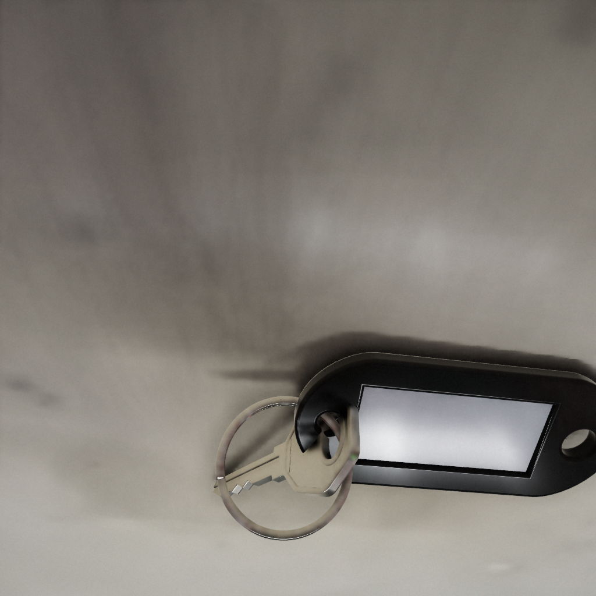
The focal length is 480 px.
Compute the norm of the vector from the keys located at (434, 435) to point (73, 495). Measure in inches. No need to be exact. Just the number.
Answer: 3
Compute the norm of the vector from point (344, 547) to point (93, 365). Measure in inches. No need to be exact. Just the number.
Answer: 3
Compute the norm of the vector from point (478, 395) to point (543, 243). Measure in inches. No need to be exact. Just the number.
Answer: 1
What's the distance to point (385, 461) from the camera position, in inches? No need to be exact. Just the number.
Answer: 3
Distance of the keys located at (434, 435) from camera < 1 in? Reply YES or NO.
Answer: NO
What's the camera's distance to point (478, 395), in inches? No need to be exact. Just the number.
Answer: 3
